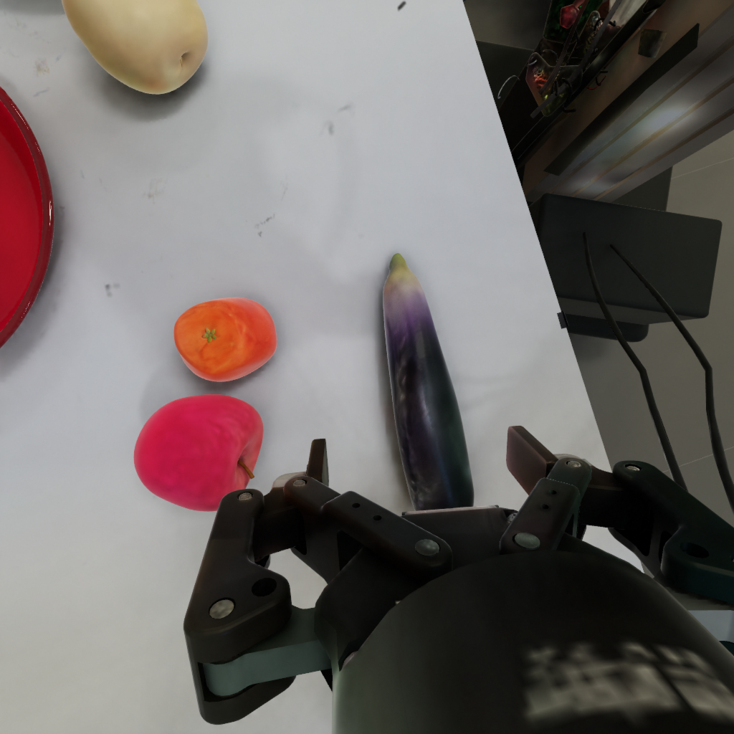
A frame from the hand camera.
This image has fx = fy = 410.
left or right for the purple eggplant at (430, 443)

right

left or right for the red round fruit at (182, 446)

left

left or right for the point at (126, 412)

left

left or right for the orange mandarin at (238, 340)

left

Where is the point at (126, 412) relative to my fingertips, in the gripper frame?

left by 7.8 inches, down by 0.8 inches and forward by 4.3 inches

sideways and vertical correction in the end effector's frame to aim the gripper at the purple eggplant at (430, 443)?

right by 0.9 inches and down by 1.2 inches

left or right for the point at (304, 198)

left

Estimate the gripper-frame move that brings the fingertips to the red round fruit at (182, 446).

left by 4.9 inches, down by 0.5 inches and forward by 1.0 inches

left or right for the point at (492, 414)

right

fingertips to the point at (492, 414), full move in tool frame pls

right by 3.2 inches, down by 1.1 inches and forward by 4.1 inches

